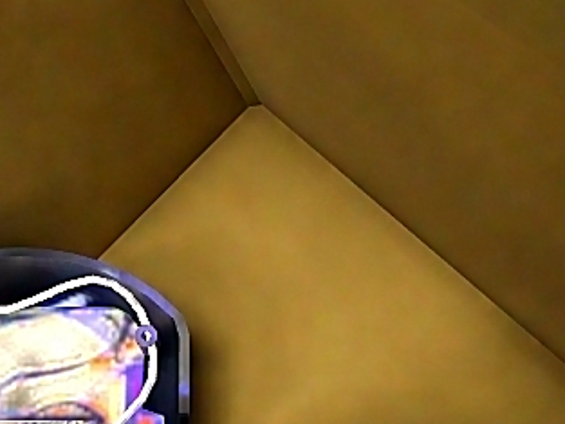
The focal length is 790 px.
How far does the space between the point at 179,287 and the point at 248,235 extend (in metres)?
0.027

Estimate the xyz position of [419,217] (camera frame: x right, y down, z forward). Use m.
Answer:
(0.036, 0.002, 0.213)

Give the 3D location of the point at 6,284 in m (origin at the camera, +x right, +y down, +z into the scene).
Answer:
(-0.078, 0.020, 0.214)

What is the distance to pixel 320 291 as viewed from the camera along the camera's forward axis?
0.233m

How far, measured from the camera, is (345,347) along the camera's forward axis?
226mm

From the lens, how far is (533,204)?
0.475ft

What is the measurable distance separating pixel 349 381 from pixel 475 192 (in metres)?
0.081

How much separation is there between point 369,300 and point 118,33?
10.2 centimetres

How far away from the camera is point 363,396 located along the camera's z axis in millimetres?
220

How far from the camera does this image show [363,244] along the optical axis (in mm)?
235

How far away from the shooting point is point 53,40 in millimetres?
193

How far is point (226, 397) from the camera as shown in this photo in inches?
9.01

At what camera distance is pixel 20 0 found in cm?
18.1

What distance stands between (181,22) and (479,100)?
113 millimetres

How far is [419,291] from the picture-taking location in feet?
0.744

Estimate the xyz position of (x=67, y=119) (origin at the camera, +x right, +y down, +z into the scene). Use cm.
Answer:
(-5.9, -2.5, 21.1)

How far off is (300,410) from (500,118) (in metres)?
0.121

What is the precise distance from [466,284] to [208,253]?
0.254 feet
